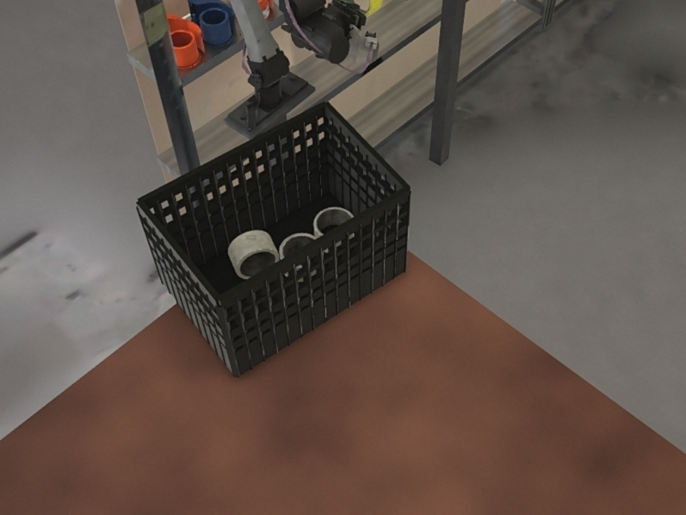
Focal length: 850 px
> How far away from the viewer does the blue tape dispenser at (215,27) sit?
2.17 m
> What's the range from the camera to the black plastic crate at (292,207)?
1.93 m
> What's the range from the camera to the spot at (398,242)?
1.73 m
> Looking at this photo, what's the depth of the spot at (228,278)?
1.84 m
